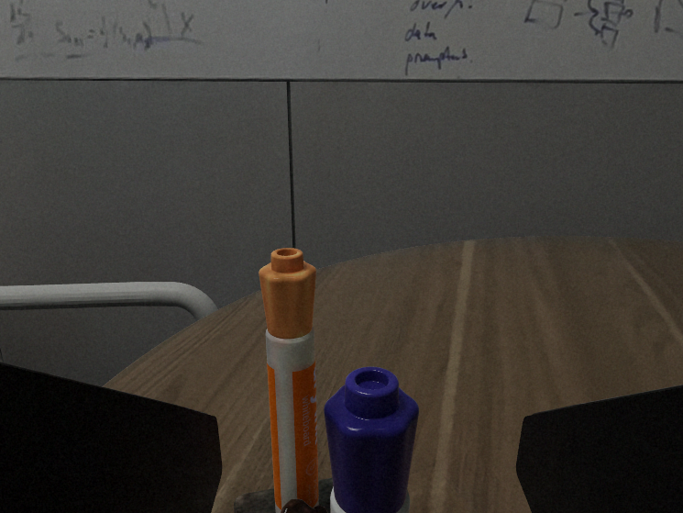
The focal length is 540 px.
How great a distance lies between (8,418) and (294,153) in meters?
1.12

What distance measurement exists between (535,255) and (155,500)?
1.984 feet

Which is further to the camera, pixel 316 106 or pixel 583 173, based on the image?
pixel 316 106

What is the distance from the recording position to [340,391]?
0.12 meters

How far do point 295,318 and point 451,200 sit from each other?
908 millimetres

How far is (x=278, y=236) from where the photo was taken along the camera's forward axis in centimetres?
121.3

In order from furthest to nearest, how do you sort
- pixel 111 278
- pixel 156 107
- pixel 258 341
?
1. pixel 111 278
2. pixel 156 107
3. pixel 258 341

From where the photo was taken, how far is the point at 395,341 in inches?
16.76

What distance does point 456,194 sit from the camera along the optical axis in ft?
3.43

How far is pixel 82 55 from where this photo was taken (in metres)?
1.24

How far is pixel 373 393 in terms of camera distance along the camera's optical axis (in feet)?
0.34

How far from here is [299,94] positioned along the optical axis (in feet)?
3.58

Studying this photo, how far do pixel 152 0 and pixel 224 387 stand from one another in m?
1.04

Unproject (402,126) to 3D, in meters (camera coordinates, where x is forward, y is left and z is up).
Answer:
(1.038, -0.118, 0.250)

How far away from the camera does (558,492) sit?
0.241 feet

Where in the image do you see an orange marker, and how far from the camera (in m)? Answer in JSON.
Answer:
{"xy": [292, 398], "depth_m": 0.192}

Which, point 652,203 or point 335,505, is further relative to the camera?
point 652,203

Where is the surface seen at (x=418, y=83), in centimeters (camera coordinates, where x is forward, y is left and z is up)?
(100.4, -14.3, 32.0)
